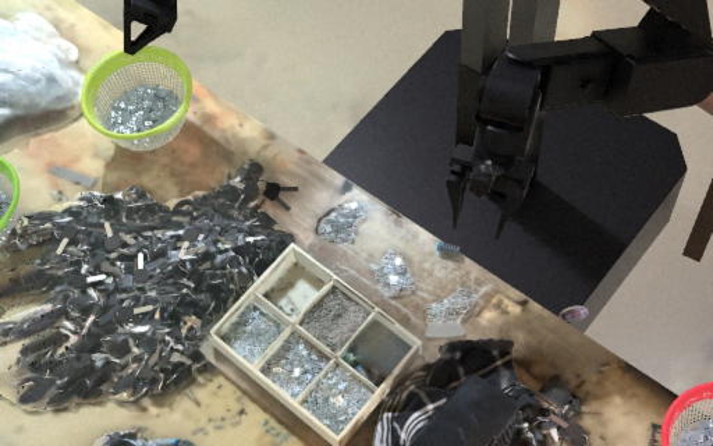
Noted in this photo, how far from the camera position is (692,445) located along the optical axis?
4.680 feet

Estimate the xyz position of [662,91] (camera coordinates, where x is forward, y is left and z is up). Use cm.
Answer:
(152.8, -40.2, 17.3)

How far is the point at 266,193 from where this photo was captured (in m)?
1.644

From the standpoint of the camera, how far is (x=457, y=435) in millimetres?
1418

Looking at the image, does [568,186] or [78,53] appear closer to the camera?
[78,53]

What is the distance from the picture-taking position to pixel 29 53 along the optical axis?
5.816 feet

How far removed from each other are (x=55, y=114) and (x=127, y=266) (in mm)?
313

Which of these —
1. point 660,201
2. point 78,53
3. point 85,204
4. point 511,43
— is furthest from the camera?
point 660,201

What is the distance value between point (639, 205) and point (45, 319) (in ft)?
4.118

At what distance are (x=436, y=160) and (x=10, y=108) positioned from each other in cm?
95.8

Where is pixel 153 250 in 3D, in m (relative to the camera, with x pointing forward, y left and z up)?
(1.560, 0.272, -0.036)

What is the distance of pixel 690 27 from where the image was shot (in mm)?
1516

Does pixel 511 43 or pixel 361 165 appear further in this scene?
pixel 361 165

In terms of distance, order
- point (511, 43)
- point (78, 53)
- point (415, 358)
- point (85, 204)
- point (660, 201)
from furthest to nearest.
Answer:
point (660, 201)
point (511, 43)
point (78, 53)
point (85, 204)
point (415, 358)

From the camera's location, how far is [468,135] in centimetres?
223.7

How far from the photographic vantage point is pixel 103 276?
153.2cm

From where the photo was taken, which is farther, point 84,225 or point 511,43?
point 511,43

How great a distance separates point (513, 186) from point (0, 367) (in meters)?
0.707

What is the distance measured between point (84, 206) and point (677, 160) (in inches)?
49.95

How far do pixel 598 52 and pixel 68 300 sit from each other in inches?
29.83

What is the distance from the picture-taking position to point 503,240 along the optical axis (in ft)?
7.492

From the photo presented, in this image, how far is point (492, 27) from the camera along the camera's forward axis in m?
1.975

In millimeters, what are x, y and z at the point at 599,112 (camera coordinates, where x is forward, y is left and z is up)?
(2425, -507, 231)
